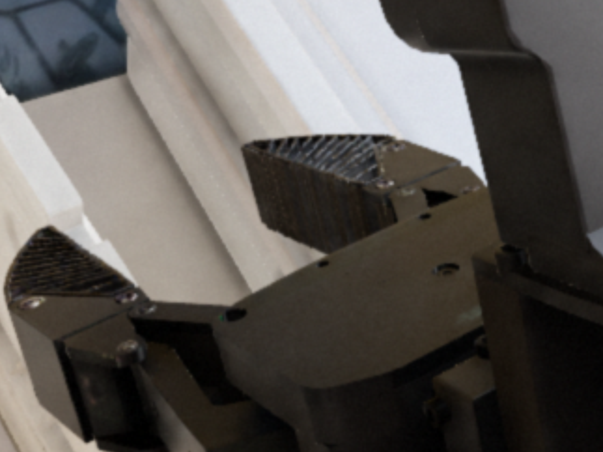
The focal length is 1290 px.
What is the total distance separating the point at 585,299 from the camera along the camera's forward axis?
0.544 ft

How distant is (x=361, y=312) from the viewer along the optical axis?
0.745 ft

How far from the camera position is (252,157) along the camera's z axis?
0.364 meters

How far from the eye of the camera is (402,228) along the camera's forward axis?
0.257 m

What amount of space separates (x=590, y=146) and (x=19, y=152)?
11.23 inches

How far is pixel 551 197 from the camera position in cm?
16.6

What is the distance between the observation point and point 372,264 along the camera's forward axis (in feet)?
0.802

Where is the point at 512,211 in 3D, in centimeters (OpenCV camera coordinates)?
(2.8, -0.2, 17.5)

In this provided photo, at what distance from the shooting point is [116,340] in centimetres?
27.1

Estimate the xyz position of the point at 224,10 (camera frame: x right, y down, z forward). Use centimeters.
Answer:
(-3.6, -10.2, 60.8)

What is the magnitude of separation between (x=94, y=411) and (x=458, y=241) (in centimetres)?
9.0

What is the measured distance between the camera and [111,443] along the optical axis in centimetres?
27.9

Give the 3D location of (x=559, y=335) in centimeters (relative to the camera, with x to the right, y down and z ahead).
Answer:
(3.6, 1.5, 18.2)

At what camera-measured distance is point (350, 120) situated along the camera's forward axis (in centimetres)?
57.3

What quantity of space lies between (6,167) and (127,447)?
17.6cm
